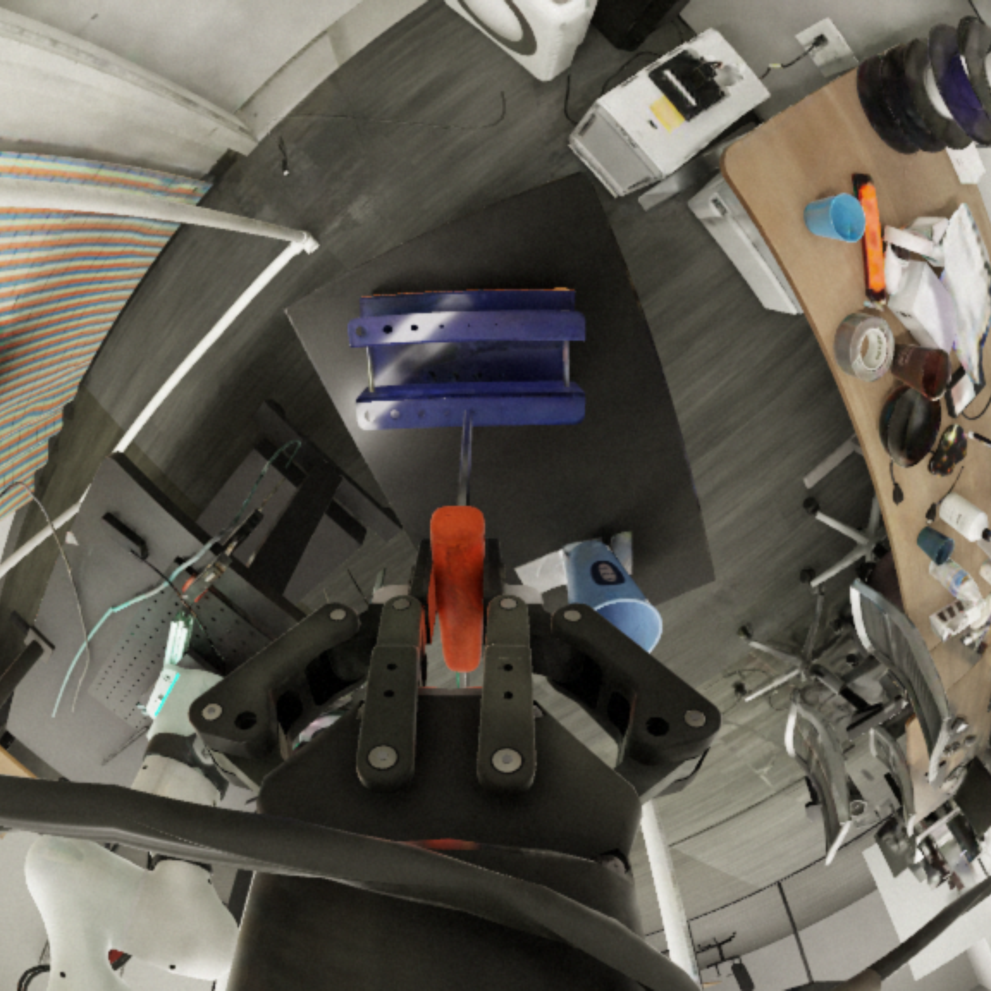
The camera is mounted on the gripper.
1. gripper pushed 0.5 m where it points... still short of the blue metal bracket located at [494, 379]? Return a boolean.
False
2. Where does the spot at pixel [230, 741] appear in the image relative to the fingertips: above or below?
Below.
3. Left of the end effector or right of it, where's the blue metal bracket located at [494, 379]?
Right.
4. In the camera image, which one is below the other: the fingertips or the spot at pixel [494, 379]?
The fingertips.
